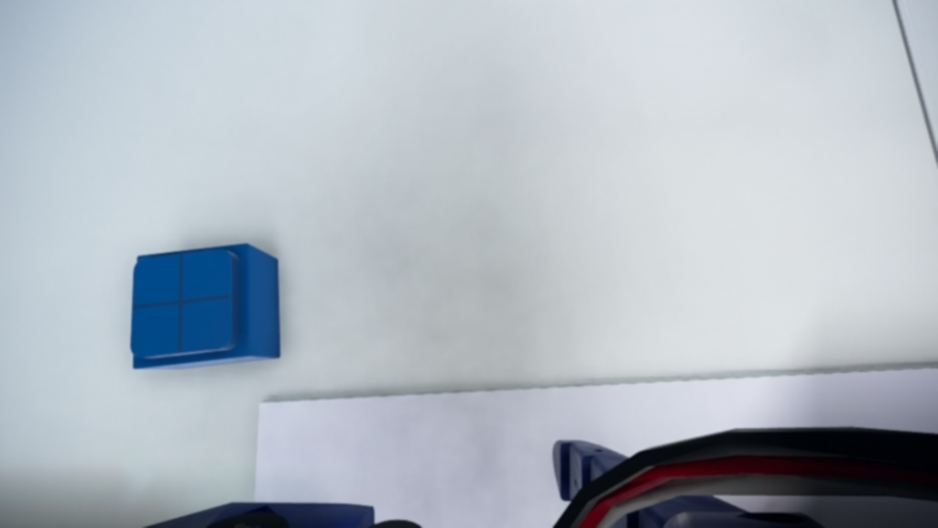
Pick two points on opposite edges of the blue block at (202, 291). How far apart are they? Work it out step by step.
Actual span: about 3.1 cm
Edge pixels: (198, 248), (211, 365)
Span in the image = sqrt((211 - 198)^2 + (365 - 248)^2) = 118 px
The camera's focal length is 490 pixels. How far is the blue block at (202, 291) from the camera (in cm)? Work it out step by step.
Depth = focal length * actual span / span in the image = 490 * 3.1 / 118 = 12.9 cm
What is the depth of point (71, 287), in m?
0.153
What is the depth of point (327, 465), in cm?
13.7
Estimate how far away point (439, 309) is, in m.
0.148
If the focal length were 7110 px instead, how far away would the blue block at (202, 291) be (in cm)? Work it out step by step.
Depth = focal length * actual span / span in the image = 7110 * 3.1 / 118 = 186.8 cm
